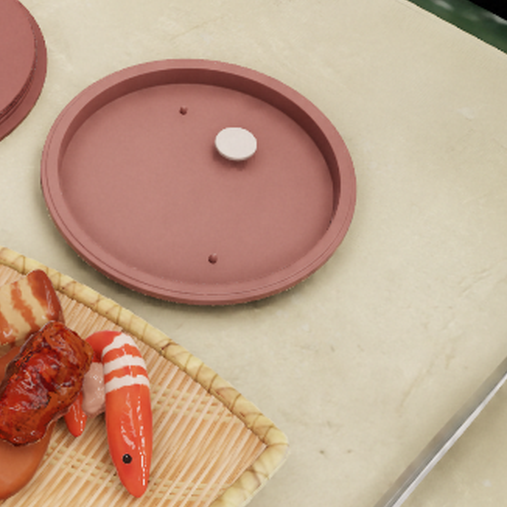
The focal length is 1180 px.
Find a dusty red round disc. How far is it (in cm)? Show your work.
Position in the image: (244, 176)
Opposite edges: (40, 181), (355, 181)
Size in the image = 355 - 40 = 315 px
Actual size ~ 14.3 cm
Depth = focal length * actual size / size in the image = 1180 * 14.3 / 315 = 53.6 cm
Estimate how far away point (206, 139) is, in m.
0.562
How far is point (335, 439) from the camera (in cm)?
46.8
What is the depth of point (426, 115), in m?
0.583
